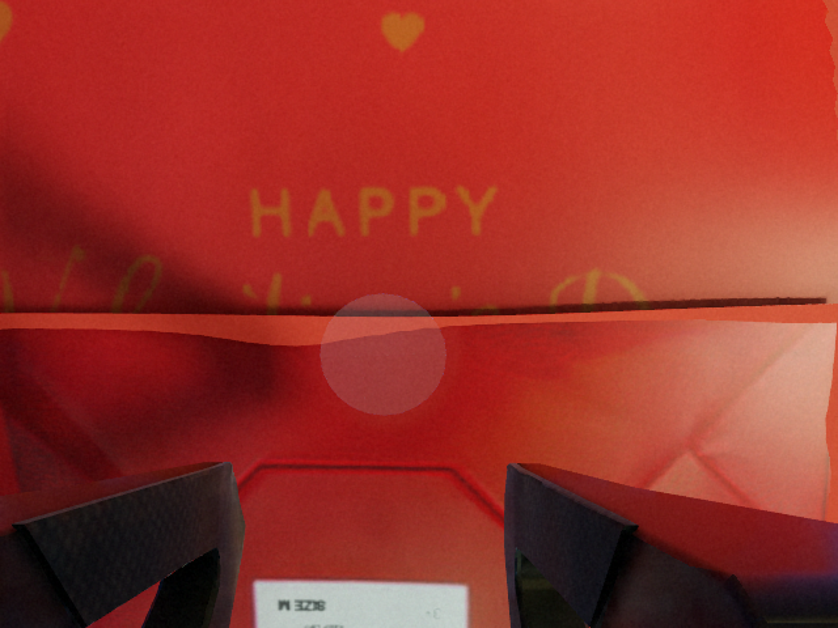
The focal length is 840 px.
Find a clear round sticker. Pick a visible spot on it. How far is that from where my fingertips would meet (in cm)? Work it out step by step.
Where the fingertips would meet: at (372, 508), depth ≈ 11.8 cm
Clear round sticker: at (360, 356), depth ≈ 15.9 cm
Forward = object depth − fingertip depth = 15.9 − 11.8 = 4.1 cm
Right of the fingertips ≈ -0.4 cm
Down from the fingertips ≈ -1.9 cm
Straight-line distance = √(forward² + right² + down²) = √(4.1² + (-0.4)² + (-1.9)²) = 4.5 cm
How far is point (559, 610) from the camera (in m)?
0.101
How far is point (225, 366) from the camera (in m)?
0.165
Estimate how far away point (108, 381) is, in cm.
16.6
